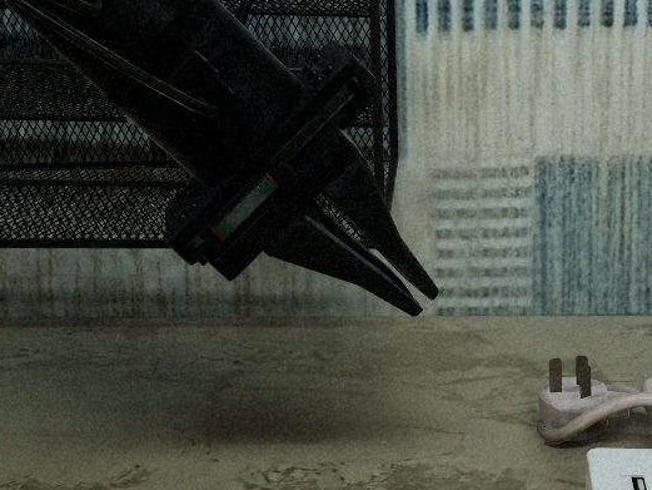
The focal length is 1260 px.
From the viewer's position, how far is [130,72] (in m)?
0.435

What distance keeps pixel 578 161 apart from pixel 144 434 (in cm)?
34.0

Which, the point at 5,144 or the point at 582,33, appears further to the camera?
the point at 5,144

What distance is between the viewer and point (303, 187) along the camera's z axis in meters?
0.478

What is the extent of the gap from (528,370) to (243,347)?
177 mm

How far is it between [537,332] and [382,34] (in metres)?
0.210

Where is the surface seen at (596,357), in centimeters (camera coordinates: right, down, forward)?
(16.1, 6.7, 74.3)

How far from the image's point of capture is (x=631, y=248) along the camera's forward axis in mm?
831

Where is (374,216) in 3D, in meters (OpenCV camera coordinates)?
(0.019, -0.011, 0.494)

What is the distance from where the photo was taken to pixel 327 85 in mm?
471

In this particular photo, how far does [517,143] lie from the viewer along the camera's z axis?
2.698 feet

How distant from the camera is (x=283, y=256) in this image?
487mm

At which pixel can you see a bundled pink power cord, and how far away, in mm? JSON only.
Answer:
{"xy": [583, 404], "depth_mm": 624}

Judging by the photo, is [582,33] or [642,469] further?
[582,33]

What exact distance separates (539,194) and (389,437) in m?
0.247

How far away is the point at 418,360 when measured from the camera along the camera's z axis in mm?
750

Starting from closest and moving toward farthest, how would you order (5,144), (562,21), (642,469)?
1. (642,469)
2. (562,21)
3. (5,144)

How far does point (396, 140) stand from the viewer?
79.8cm
